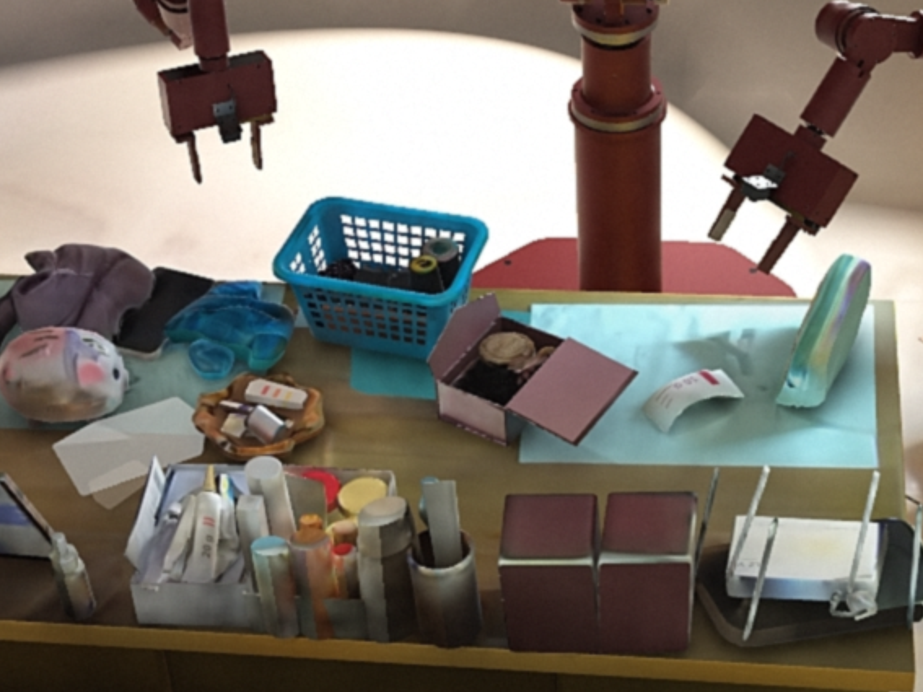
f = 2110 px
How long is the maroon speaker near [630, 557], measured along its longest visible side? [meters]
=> 0.17
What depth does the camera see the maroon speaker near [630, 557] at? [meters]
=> 2.14
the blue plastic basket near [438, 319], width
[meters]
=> 0.24
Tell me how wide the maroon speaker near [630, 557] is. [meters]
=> 0.10
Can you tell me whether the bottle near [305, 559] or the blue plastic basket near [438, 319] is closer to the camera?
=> bottle
